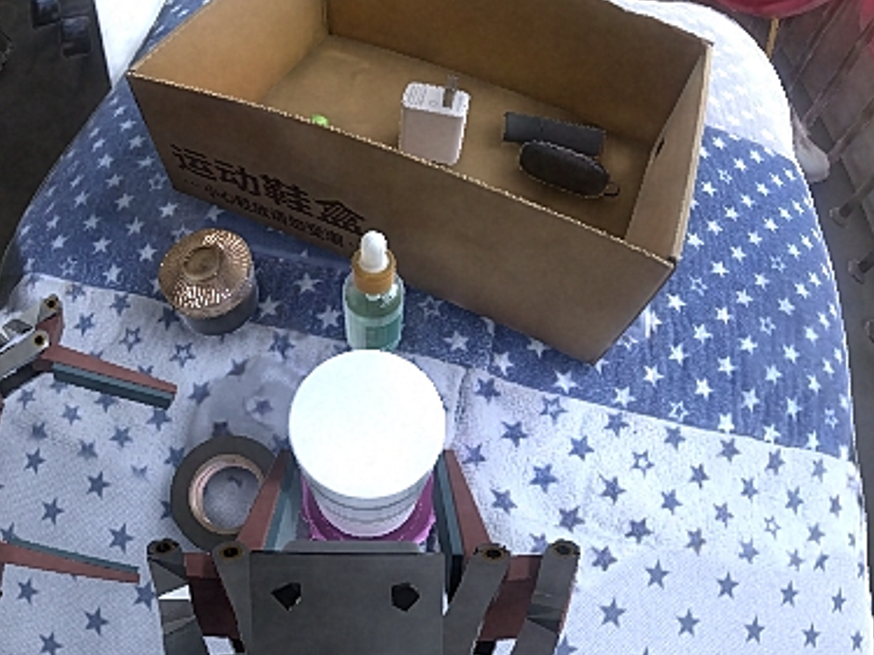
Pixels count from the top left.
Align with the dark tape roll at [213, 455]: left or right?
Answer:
Left.
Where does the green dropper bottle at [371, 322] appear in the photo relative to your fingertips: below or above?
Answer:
Above.
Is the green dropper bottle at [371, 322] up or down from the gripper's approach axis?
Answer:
Up.
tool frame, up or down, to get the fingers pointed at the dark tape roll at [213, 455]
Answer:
Down.
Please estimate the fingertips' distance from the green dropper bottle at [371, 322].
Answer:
9 centimeters.
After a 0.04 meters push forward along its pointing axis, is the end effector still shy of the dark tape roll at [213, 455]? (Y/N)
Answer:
Y.
